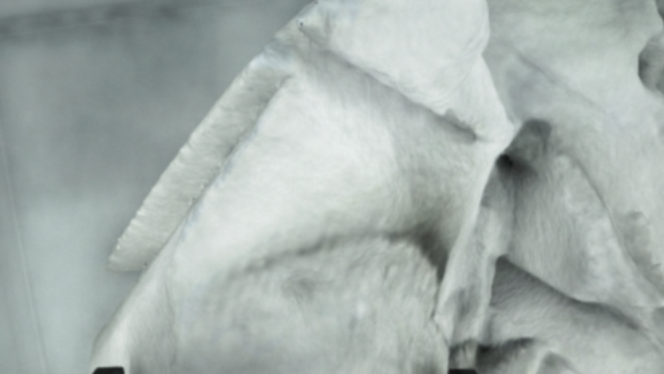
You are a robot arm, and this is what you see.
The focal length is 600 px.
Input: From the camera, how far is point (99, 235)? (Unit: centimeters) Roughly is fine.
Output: Around 22 cm.
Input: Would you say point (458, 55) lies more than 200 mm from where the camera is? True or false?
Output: false
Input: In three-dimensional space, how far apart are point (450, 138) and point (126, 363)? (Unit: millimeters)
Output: About 106 mm, straight-line.
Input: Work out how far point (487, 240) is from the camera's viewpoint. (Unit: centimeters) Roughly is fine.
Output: That's 17 cm.
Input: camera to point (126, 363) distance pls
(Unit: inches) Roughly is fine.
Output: Close to 6 in.
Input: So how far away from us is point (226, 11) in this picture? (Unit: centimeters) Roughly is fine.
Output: 21 cm, roughly.
